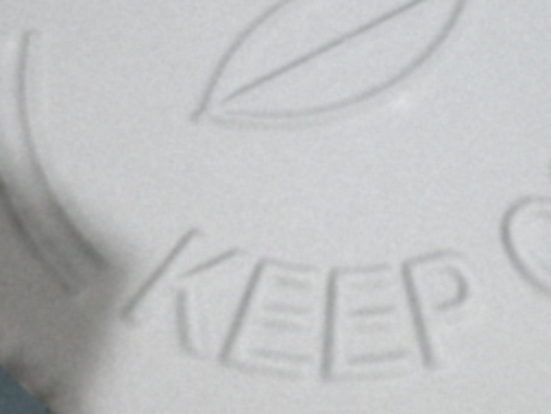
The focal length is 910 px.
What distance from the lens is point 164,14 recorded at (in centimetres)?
4.4

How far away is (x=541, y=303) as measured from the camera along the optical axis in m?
0.04

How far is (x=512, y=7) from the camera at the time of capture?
42 mm

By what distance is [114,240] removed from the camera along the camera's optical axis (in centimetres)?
3.9

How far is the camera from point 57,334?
3.8cm

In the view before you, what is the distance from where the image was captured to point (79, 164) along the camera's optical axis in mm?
41

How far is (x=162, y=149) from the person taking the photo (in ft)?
0.14

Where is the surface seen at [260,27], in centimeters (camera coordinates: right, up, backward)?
(-0.1, 0.8, -4.3)

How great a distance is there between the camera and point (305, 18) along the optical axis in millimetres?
43

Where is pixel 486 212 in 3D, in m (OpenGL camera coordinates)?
(0.009, 0.000, -0.038)

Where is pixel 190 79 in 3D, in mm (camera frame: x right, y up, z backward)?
(-4, 6, -42)

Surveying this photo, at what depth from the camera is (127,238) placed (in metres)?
0.04
